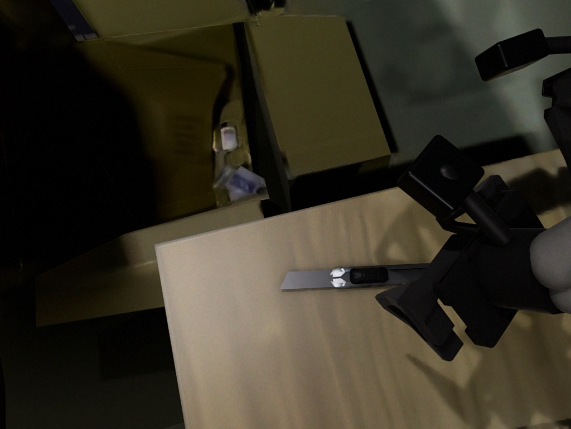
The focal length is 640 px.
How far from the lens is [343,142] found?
1.233 m

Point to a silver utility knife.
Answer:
(374, 280)

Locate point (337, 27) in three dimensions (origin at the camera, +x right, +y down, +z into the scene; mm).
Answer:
(107, -388, 1329)

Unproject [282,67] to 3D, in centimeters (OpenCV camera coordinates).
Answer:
(-0.6, -29.7, 130.3)

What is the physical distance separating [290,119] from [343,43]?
8.04 inches

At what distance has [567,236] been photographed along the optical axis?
391 millimetres

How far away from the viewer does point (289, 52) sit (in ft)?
4.316

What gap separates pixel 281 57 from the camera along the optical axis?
131.2 cm

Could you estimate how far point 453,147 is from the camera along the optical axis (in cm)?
43.0

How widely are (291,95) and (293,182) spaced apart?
0.184 metres

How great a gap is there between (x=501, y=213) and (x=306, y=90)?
86.2cm

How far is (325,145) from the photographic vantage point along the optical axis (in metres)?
1.233

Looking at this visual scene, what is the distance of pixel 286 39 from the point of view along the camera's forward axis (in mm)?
1327

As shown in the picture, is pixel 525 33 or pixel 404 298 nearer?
pixel 404 298

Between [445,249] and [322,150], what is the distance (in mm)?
779

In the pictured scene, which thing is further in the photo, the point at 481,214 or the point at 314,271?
the point at 314,271

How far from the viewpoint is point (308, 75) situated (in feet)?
4.239

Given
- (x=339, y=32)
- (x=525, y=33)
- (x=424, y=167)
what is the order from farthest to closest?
(x=339, y=32) > (x=525, y=33) > (x=424, y=167)
